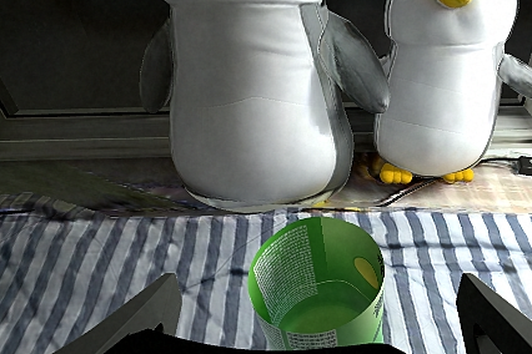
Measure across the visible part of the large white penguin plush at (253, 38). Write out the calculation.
Real size ≈ 18.0 cm
Opposite edges: (150, 38), (365, 38)
Size in pixels = 365 - 150 = 215 px
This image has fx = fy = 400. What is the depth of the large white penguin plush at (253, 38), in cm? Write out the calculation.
Distance = focal length * real size / size in pixels = 400 * 18.0 / 215 = 33.5 cm
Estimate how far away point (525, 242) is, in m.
0.332
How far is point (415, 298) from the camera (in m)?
0.294
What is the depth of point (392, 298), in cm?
29.4
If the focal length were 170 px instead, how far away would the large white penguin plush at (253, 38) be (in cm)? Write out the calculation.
Distance = focal length * real size / size in pixels = 170 * 18.0 / 215 = 14.2 cm
